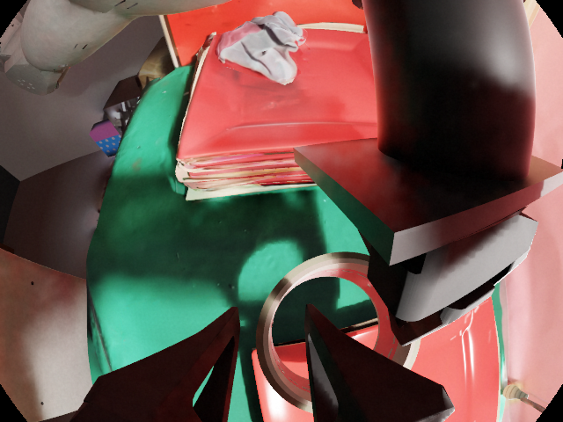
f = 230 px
Q1. Is the distance from the camera to the surface at (316, 100) smaller than the distance from the camera to the surface at (313, 160)? Return a boolean.
A1. False

Q2. Can you estimate how far the surface at (442, 32) is from the surface at (313, 160)? Reply in plain English.
A2. The direct distance between the surface at (313, 160) and the surface at (442, 32) works out to 4.9 cm.

Q3. Give me the direct distance from the surface at (224, 57) to the surface at (53, 284). Reply in plain English.
A3. The straight-line distance between the surface at (224, 57) and the surface at (53, 284) is 33.3 cm.

Q4. what is distance of the surface at (337, 126) to the camera
Reply in plain English.
A4. The surface at (337, 126) has a depth from the camera of 19.9 cm.

Q5. Estimate the camera's range to the surface at (442, 32). Reply in plain English.
A5. The range from the camera to the surface at (442, 32) is 3.0 cm.

Q6. How far away from the viewer does the surface at (53, 284) sit? Reply in plain English.
A6. The surface at (53, 284) has a depth from the camera of 15.9 cm.

Q7. Is the surface at (224, 57) nearer the camera than the surface at (500, 86) is? Return a boolean.
A7. False

